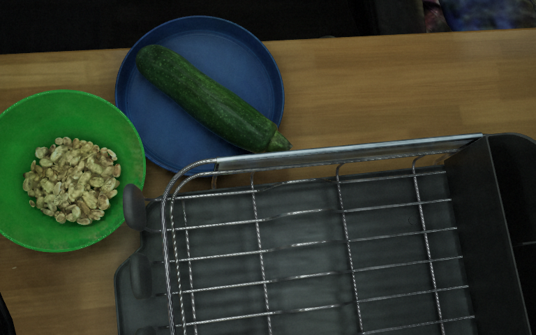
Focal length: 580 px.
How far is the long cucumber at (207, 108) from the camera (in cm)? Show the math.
Actual size ≈ 4.8 cm
Endpoints: (198, 122), (224, 86)
Apparent size = √((224 - 198)² + (122 - 86)²) = 44 px
Distance from the camera = focal length × actual size / apparent size = 580 × 4.8 / 44 = 63.3 cm
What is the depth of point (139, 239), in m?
0.61
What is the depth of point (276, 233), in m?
0.60
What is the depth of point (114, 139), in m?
0.60
